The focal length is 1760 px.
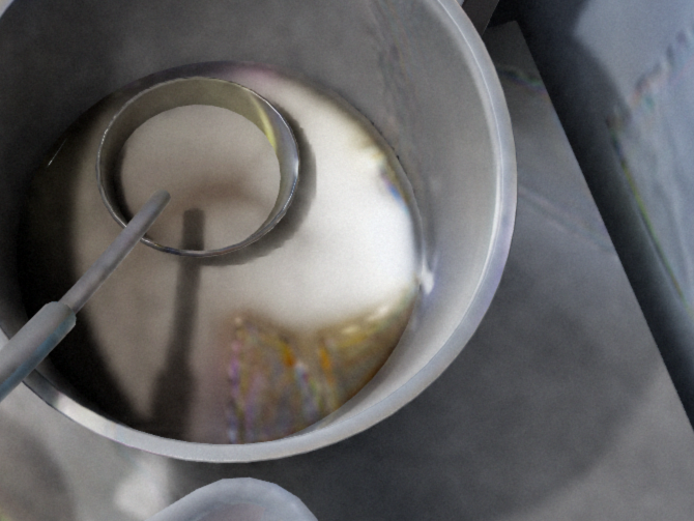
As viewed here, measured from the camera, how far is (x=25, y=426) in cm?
93.2

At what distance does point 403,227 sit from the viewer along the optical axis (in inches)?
37.91

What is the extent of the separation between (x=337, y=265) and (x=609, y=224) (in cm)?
24.6

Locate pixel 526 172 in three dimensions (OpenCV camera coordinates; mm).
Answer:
(104, -51, 1019)

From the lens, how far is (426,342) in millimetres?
905

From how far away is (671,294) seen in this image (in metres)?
1.066

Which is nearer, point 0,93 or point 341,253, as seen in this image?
point 0,93

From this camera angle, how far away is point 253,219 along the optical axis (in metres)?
0.953

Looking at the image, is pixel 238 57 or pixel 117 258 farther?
pixel 238 57

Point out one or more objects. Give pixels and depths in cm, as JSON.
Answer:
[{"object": "long handled ladle", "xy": [51, 319], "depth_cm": 78.7}]

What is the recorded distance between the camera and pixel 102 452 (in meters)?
0.934

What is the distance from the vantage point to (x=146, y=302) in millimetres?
931

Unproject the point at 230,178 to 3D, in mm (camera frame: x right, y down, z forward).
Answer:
(-63, -44, 958)

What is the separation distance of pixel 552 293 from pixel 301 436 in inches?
10.11

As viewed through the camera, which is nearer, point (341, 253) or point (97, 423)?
point (97, 423)

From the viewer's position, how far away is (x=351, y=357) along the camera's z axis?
0.936m

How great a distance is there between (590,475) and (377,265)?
0.547 feet

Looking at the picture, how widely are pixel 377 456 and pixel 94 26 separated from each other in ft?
0.899
